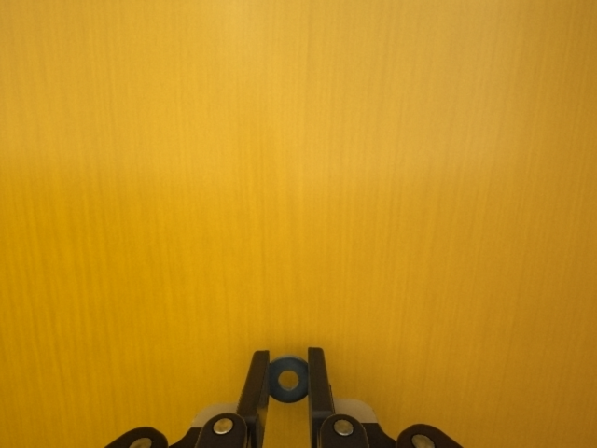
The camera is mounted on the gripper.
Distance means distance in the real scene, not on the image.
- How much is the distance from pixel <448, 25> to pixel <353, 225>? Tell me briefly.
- The distance is about 95 mm.
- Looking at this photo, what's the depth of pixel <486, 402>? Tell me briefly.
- It's roughly 143 mm from the lens.
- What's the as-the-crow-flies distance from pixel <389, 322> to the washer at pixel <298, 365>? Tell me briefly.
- My estimate is 50 mm.
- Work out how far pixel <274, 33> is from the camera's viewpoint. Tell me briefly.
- The depth is 124 mm.
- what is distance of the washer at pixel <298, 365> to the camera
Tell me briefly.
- That's 117 mm.
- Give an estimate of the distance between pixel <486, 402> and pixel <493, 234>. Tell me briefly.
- Around 85 mm, point to point.
